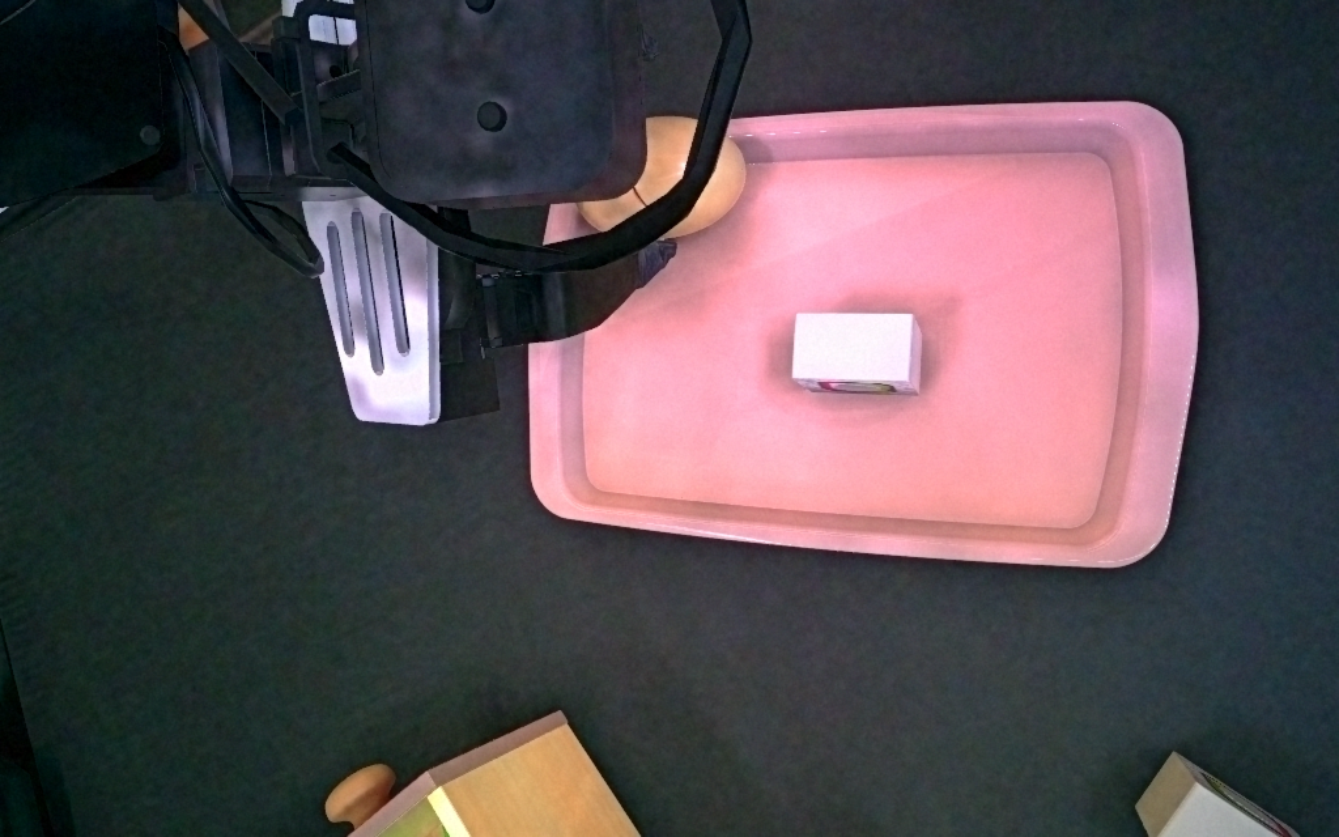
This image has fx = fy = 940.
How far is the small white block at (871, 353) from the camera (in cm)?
31.6
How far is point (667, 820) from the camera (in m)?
0.341
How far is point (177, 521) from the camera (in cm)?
42.8
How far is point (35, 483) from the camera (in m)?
0.459
